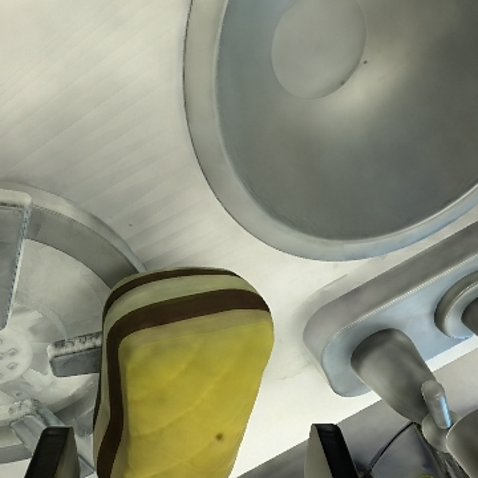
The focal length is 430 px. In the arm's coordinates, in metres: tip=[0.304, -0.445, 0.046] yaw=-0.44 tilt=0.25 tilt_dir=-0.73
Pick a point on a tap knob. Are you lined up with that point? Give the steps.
Tap knob: at (414, 381)
Where the gripper would land: (163, 332)
Gap right in the image ~ 0.103 m
Gap up in the image ~ -0.034 m
Image right, in the arm's axes = (cos(yaw), sin(yaw)) = (cos(-0.44), sin(-0.44)) = (0.905, -0.426)
Image up, in the arm's axes = (-sin(yaw), cos(yaw)) = (0.426, 0.905)
Move = gap right * image right + gap up * image up = 0.103 * (0.905, -0.426) + (-0.034) * (0.426, 0.905) = (0.079, -0.075) m
Target = tip + move = (0.304, -0.445) + (0.079, -0.075) = (0.383, -0.520) m
Length of the move = sqrt(0.079**2 + (-0.075)**2) = 0.109 m
Lined up (within 0.02 m)? 0.109 >= 0.02, so no
